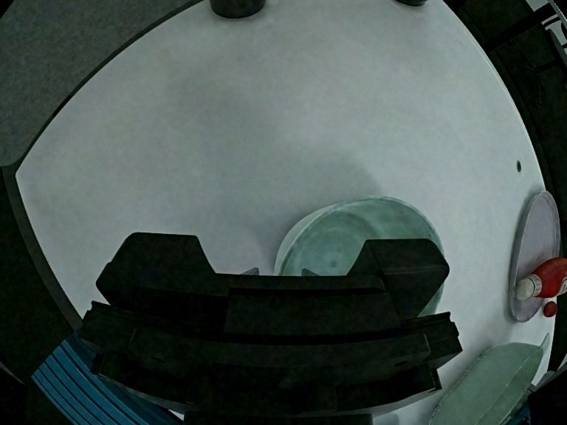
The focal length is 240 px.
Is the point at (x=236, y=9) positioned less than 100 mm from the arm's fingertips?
no

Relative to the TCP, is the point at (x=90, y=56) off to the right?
no

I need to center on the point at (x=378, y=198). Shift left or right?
right

